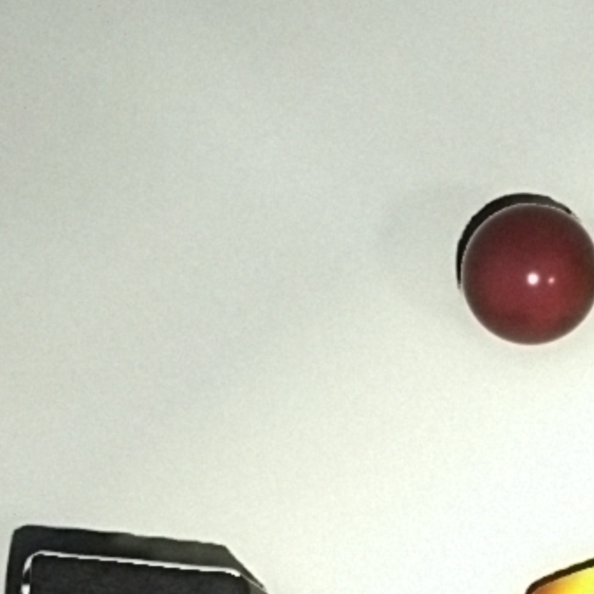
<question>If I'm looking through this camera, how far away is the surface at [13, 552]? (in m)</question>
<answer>1.84 m</answer>
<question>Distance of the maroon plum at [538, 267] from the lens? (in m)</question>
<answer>1.77 m</answer>
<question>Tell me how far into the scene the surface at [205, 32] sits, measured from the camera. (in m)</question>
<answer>1.87 m</answer>
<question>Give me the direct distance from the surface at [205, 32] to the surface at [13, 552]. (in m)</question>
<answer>0.21 m</answer>
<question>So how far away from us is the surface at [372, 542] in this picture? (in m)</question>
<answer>1.81 m</answer>
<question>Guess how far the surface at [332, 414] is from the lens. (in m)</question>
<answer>1.82 m</answer>
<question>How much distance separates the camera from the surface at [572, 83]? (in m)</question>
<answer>1.83 m</answer>
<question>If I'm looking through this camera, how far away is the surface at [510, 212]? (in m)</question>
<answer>1.78 m</answer>
